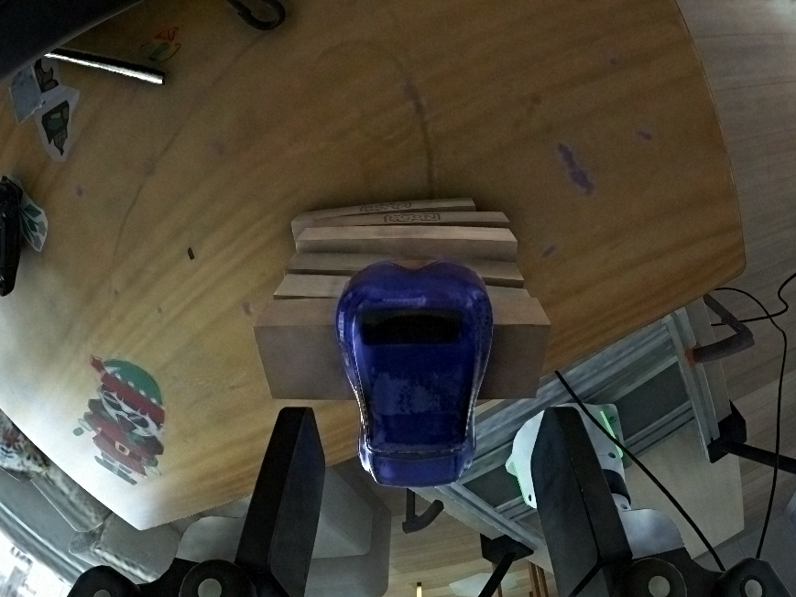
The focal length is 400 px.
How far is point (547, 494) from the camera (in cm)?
7.8
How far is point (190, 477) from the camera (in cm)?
28.0
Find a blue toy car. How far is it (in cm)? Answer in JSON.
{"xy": [420, 327], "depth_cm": 7.2}
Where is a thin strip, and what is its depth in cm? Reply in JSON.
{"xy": [81, 59], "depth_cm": 10.1}
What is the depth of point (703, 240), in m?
0.17
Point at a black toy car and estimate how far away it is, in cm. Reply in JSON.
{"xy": [0, 267], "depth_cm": 14.6}
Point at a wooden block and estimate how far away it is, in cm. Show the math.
Pixel: (336, 239)
Opposite edges: (300, 234), (517, 246)
Size in the image = √((517 − 300)² + (246 − 234)²) = 217 px
True size ≈ 7.5 cm
Distance from the camera = focal length × true size ÷ size in the image = 400 × 7.5 ÷ 217 = 13.8 cm
